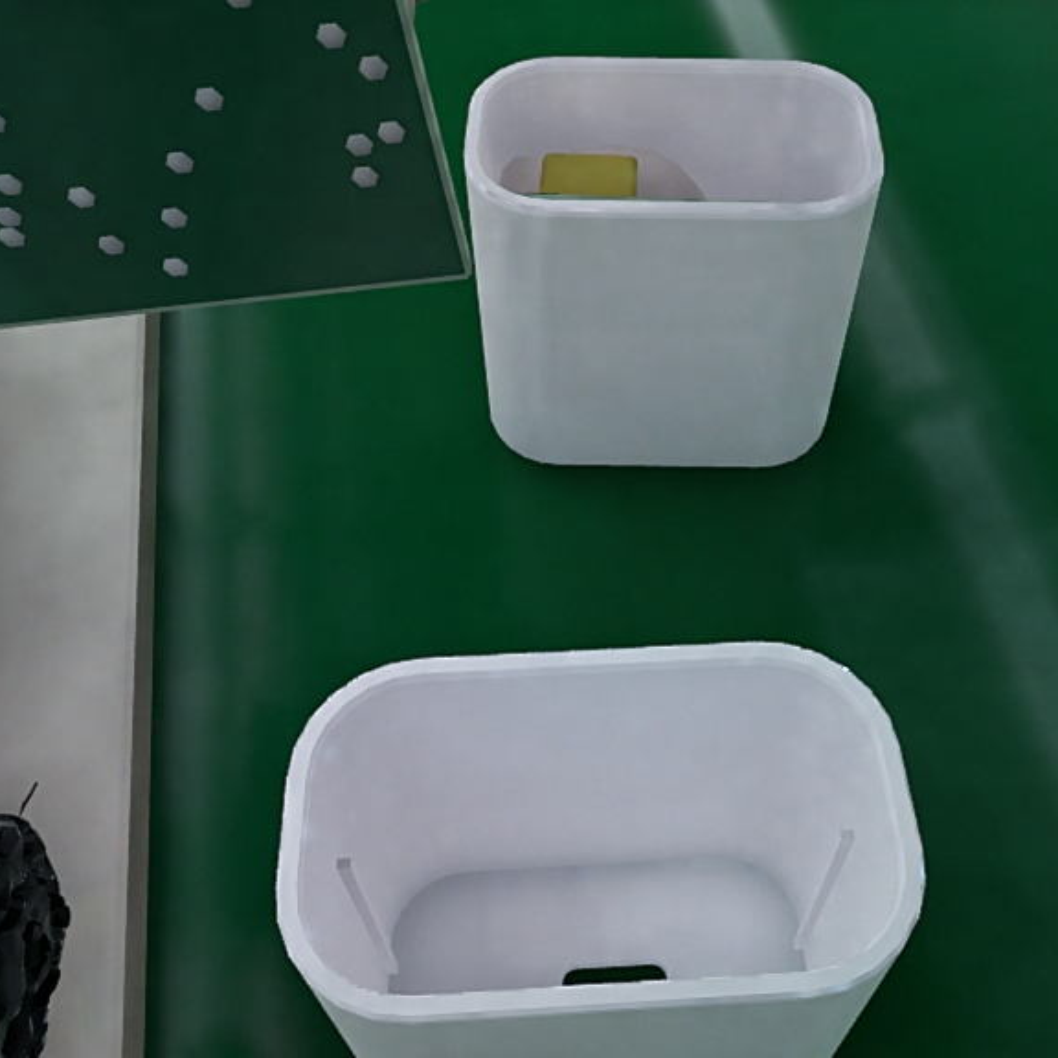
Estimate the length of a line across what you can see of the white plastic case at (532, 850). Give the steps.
Physical size: about 4.4 cm
Edges: (281, 850), (921, 850)
Size in the image = 921 - 281 = 640 px
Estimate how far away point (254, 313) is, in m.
0.176
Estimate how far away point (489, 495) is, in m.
0.157
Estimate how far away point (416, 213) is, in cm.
7.4
